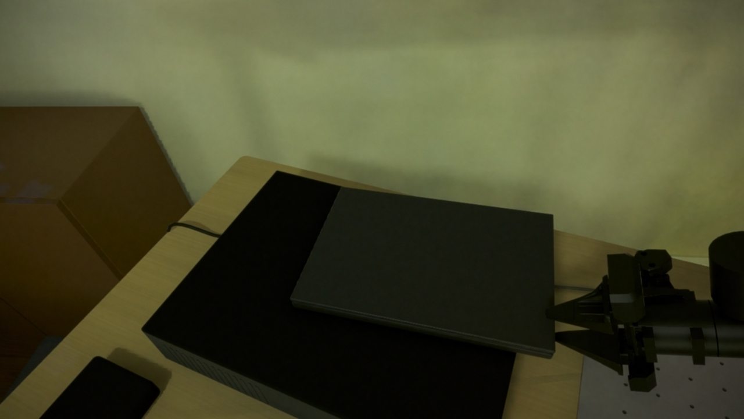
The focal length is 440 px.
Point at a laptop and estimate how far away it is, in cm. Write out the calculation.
Location: (498, 285)
Edges: (317, 239), (554, 287)
Size in the image = sqrt((554 - 317)**2 + (287 - 239)**2) = 242 px
True size ~ 33.8 cm
Depth = focal length * true size / size in the image = 440 * 33.8 / 242 = 61.5 cm
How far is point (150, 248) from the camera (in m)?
1.527
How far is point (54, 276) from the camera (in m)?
1.413
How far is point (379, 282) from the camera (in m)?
0.605
